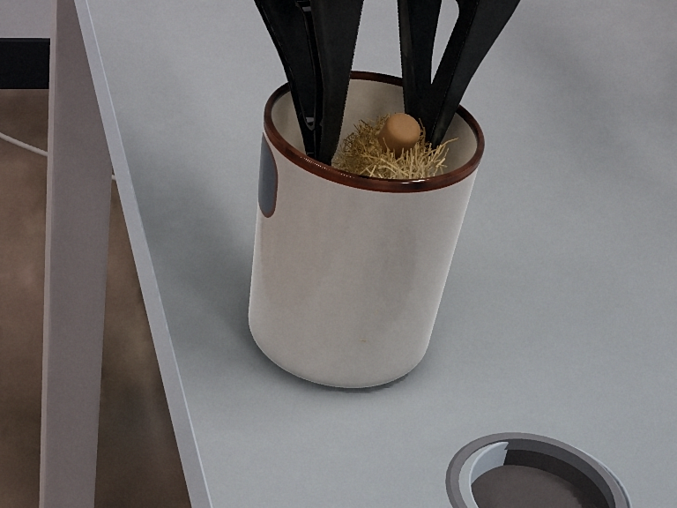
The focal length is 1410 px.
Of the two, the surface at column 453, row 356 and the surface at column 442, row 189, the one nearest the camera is the surface at column 442, row 189.
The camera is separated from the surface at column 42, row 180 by 201.8 cm.
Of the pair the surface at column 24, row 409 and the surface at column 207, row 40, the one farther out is the surface at column 24, row 409.
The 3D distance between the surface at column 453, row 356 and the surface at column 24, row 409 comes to 115.7 cm.
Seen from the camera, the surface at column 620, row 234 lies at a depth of 63.6 cm.
